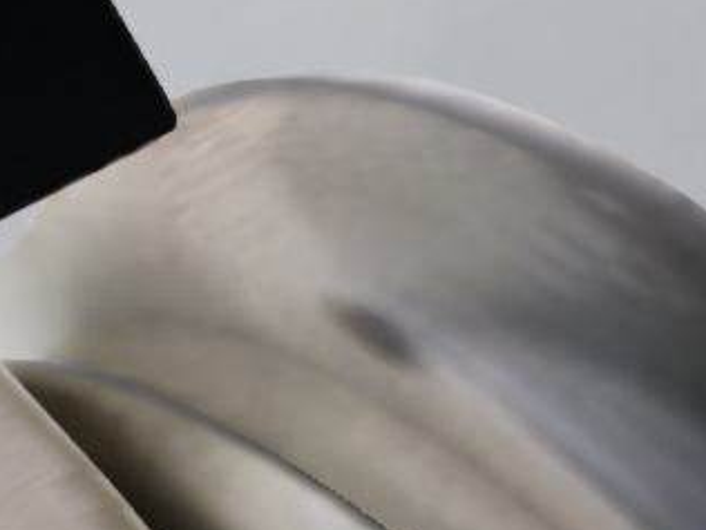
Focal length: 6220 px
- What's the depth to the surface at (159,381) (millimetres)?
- I'd estimate 539mm.
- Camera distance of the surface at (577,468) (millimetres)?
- Looks like 522mm.
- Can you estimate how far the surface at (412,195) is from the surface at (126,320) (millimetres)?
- It's about 33mm.
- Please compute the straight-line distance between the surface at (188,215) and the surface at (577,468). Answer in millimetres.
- I'd say 45mm.
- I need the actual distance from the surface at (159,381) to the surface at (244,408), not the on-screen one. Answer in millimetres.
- The distance is about 10mm.
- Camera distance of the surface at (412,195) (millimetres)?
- I'd estimate 535mm.
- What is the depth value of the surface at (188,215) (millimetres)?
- Approximately 544mm.
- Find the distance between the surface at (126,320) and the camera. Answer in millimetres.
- About 553mm from the camera.
